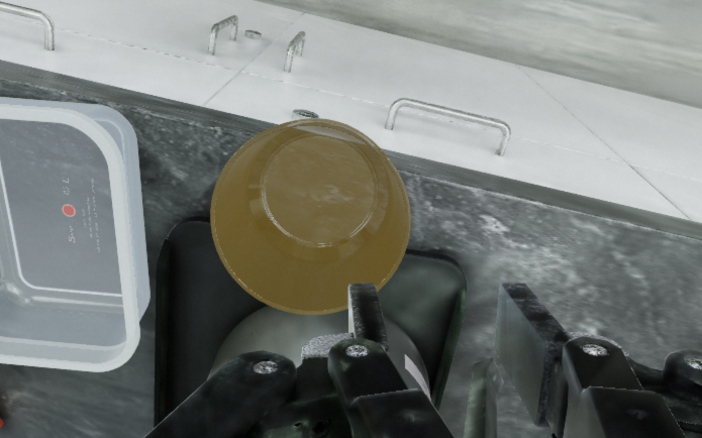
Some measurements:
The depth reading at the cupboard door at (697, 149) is 76.1 cm.
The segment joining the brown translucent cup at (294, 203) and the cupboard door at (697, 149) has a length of 59.7 cm.
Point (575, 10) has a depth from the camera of 116.4 cm.
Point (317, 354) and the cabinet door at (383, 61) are 73.8 cm apart.
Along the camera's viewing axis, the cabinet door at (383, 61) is 82.4 cm out.
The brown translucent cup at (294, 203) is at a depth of 40.4 cm.
